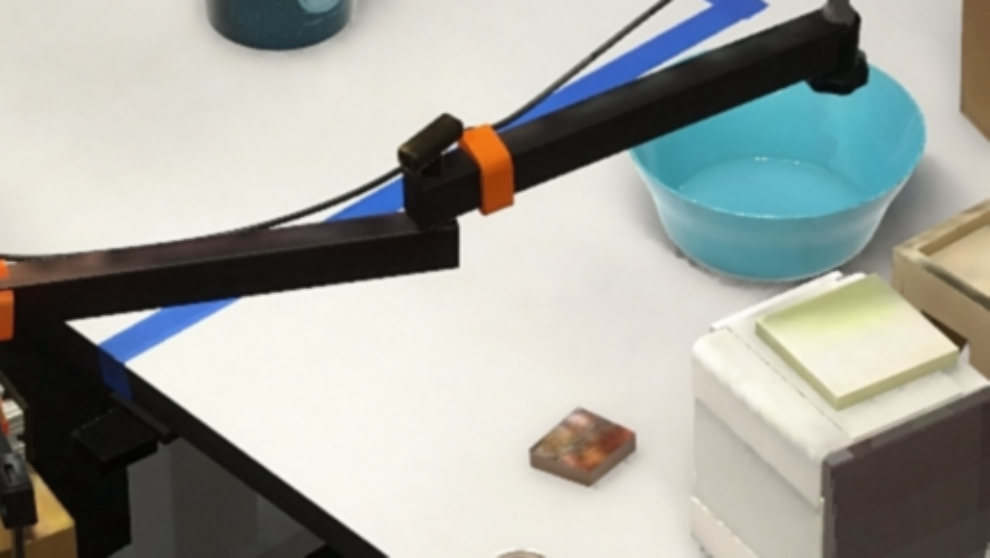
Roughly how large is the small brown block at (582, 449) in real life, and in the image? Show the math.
True size ≈ 4.7 cm
Opposite edges: (552, 475), (613, 423)
Size in pixels = sqrt((613 - 552)^2 + (475 - 423)^2) = 80 px
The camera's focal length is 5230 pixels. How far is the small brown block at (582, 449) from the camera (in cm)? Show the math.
Depth = focal length * true size / size in pixels = 5230 * 4.7 / 80 = 307.3 cm
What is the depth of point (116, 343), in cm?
301.9
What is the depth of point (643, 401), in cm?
296.1
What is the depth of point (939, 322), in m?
2.887
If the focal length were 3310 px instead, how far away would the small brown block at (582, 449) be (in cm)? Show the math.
Depth = focal length * true size / size in pixels = 3310 * 4.7 / 80 = 194.5 cm
